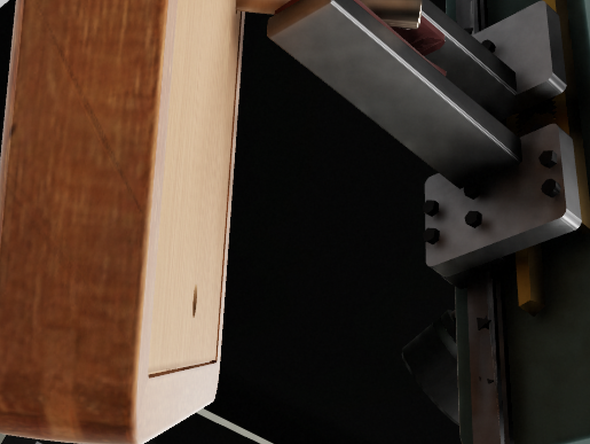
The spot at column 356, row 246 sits 1.4 metres from the camera.
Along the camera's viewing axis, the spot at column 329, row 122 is 1.3 metres out.
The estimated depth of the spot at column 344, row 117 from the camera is 1.3 metres.
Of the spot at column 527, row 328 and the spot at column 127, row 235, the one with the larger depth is the spot at column 527, row 328.
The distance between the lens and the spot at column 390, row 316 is 1.4 metres.
